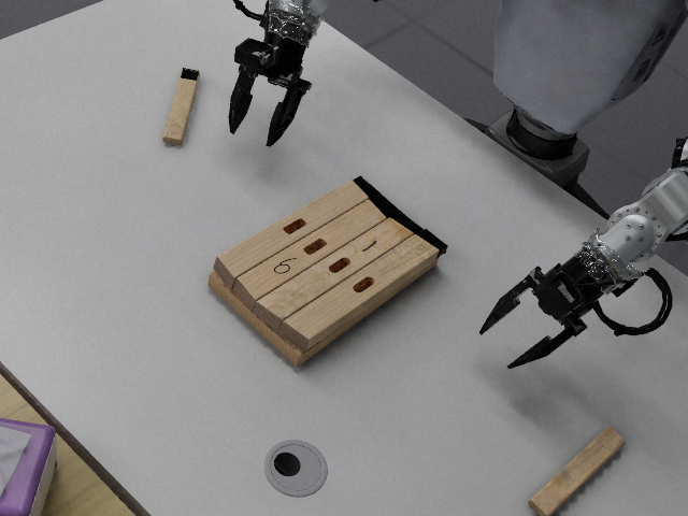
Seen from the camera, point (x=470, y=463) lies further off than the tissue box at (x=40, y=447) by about 15.1 cm.
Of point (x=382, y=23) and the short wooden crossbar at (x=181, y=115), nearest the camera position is the short wooden crossbar at (x=181, y=115).
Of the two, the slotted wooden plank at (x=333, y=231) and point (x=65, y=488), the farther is the slotted wooden plank at (x=333, y=231).
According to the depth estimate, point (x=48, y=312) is 97.2 cm from the camera.
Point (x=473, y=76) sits 268.4 cm from the camera.
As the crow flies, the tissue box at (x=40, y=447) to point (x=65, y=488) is 6.6 cm.
